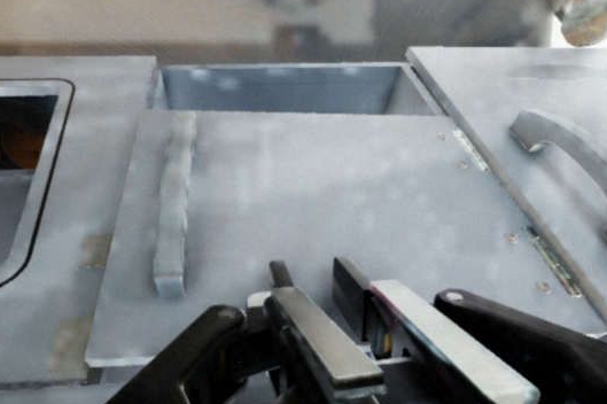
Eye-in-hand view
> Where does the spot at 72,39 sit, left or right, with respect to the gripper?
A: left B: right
A
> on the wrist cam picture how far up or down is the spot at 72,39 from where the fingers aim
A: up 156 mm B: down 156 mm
A
